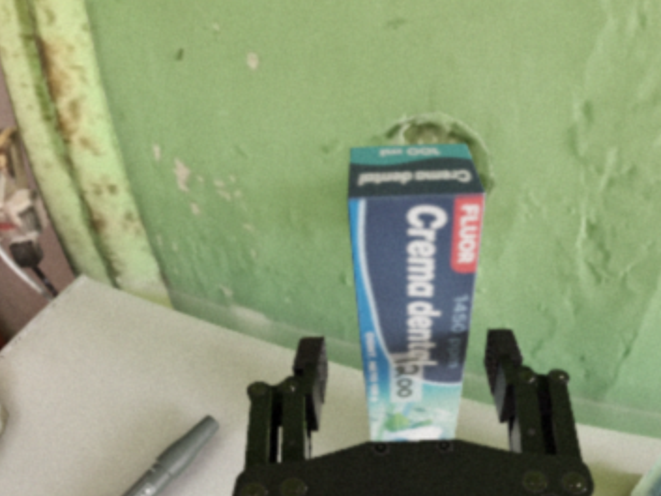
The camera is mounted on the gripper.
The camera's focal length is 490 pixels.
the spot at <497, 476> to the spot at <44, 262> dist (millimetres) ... 756
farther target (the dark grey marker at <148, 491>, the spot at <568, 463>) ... dark grey marker at <148, 491>
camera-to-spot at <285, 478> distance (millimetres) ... 114
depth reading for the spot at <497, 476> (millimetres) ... 108
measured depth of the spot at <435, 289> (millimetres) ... 156
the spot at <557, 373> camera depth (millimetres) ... 139
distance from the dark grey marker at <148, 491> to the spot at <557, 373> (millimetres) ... 223
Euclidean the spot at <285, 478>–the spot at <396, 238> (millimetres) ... 74
